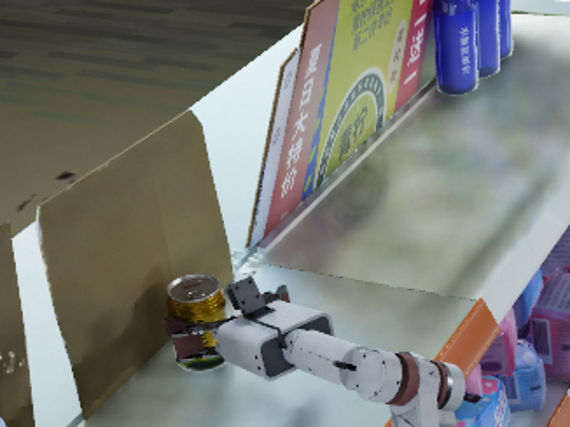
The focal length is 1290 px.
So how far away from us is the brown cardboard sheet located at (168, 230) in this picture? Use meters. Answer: 1.43 meters
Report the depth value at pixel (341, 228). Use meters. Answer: 1.66 meters
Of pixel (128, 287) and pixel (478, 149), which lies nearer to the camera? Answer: pixel (128, 287)
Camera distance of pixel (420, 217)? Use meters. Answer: 1.66 meters
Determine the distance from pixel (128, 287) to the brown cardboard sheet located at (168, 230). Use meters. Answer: 0.09 meters
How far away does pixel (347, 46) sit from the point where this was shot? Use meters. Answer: 1.71 meters
